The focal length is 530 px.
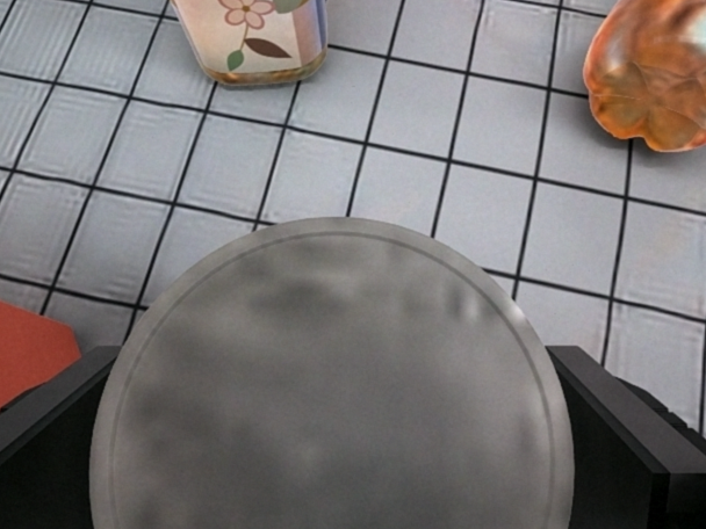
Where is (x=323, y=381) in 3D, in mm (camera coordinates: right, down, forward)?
(-4, 15, 66)

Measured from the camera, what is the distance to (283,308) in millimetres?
69

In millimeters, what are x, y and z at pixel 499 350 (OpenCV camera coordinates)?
(19, 11, 67)

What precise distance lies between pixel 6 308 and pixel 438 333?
0.17 metres

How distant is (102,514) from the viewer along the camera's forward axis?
0.199 feet

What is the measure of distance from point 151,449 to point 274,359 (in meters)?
0.02

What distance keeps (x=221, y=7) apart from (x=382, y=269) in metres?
0.17

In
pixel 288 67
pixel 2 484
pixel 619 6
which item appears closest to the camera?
pixel 2 484

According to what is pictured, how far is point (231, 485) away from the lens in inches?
2.44

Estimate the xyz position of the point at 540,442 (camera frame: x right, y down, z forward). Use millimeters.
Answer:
(23, 21, 63)

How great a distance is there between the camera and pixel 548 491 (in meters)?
0.06

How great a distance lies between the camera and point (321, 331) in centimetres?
6.8

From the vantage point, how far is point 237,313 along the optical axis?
0.225ft

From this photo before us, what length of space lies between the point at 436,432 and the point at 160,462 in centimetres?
3.3

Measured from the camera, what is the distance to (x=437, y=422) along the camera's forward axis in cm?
6.4

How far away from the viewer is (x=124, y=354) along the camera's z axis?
0.218 feet

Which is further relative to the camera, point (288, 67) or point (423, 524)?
point (288, 67)

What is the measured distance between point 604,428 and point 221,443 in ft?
0.14

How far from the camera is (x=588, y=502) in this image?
6.1 cm

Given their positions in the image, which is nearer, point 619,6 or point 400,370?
point 400,370

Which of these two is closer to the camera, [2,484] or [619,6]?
[2,484]

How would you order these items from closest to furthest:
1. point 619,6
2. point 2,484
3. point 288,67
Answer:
point 2,484 < point 619,6 < point 288,67
